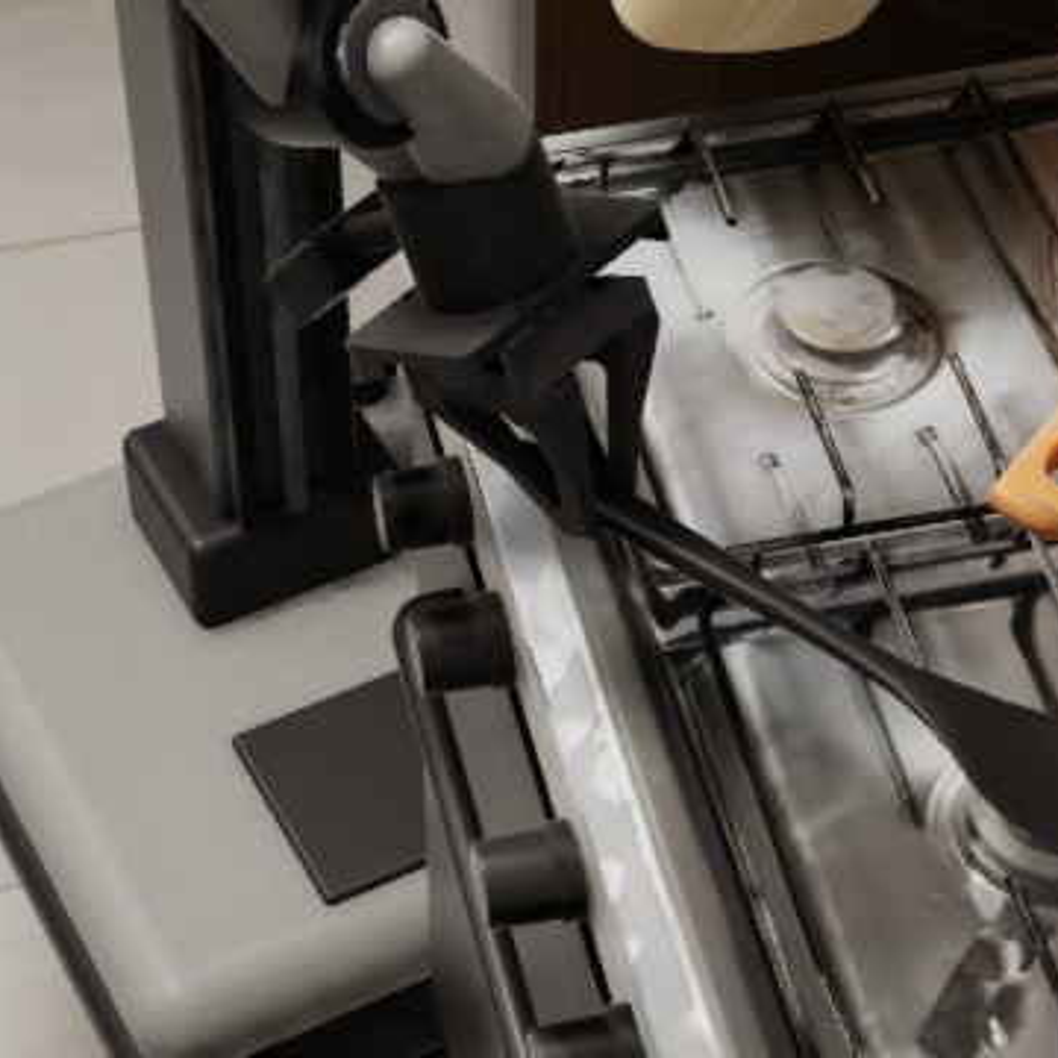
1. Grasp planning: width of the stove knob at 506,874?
4.1 cm.
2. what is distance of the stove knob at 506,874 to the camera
112.7 cm.
